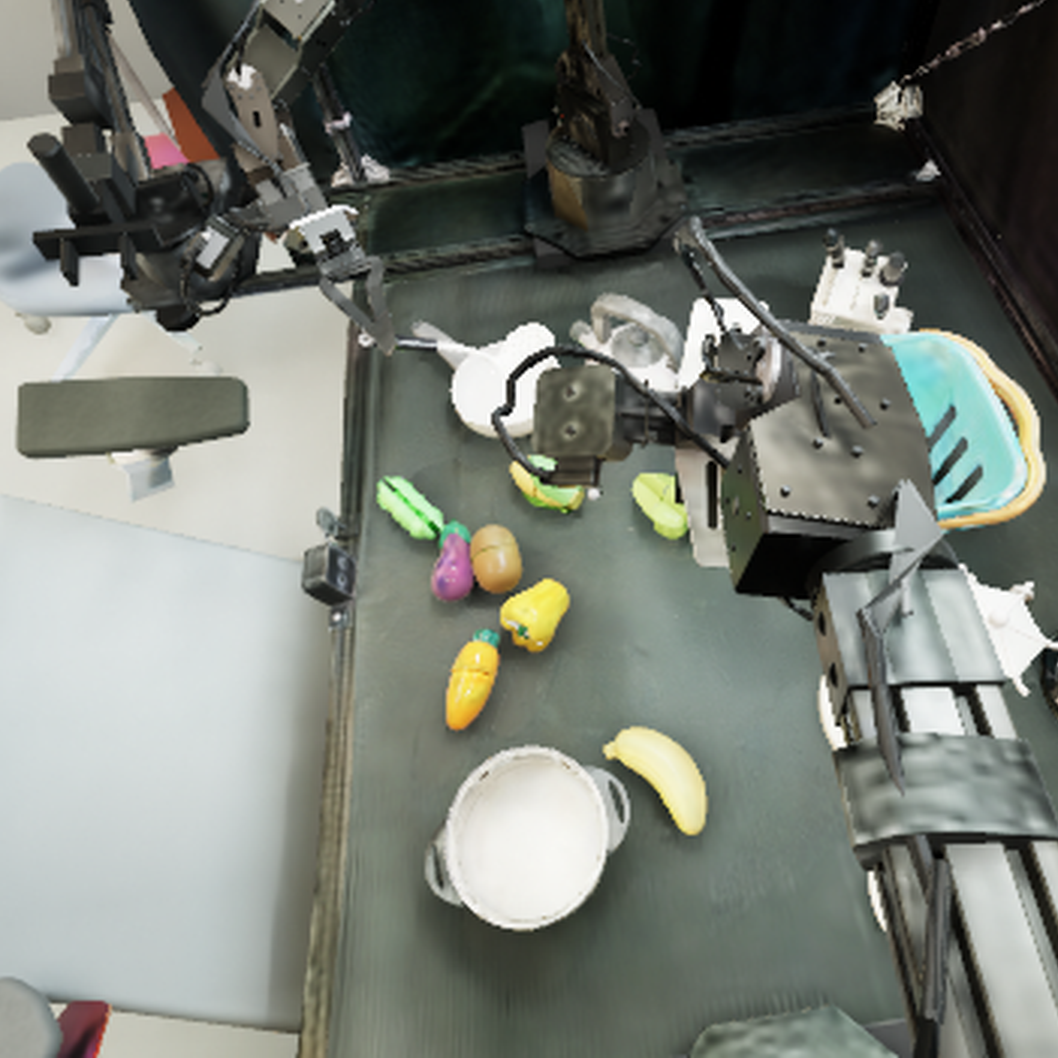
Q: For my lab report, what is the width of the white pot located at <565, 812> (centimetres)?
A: 12.1 centimeters
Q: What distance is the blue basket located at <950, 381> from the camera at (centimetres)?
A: 68.3 centimeters
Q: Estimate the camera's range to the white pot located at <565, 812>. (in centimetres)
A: 60.1 centimeters
